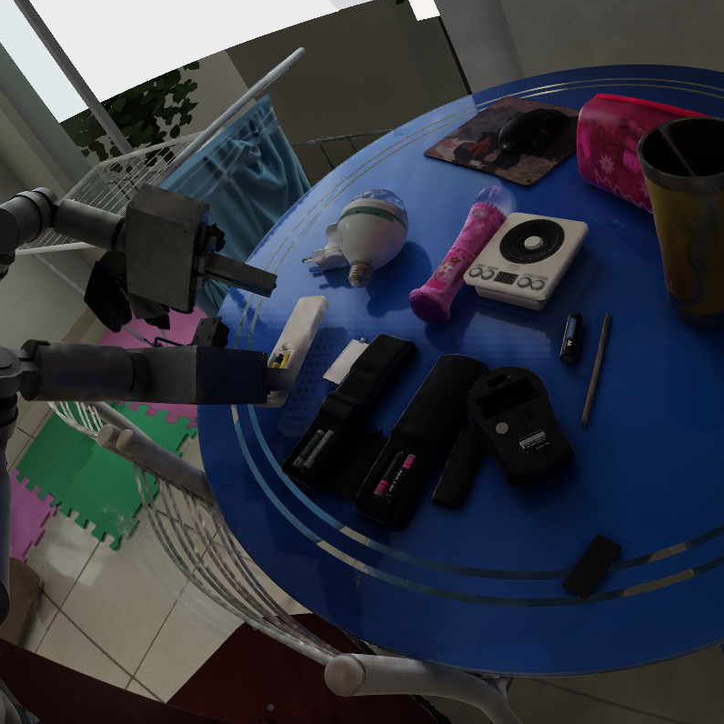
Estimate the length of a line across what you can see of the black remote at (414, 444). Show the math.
Actual span: about 17.1 cm
Edge pixels: (372, 519), (466, 355)
Span in pixels = sqrt((466 - 372)^2 + (519 - 355)^2) = 189 px
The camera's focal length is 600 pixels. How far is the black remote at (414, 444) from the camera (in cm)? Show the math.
Depth = focal length * actual span / span in pixels = 600 * 17.1 / 189 = 54.3 cm
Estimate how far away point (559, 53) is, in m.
0.908
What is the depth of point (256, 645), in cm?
95.6
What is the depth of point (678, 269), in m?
0.445
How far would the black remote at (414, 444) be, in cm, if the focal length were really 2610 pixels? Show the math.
Depth = focal length * actual span / span in pixels = 2610 * 17.1 / 189 = 236.1 cm
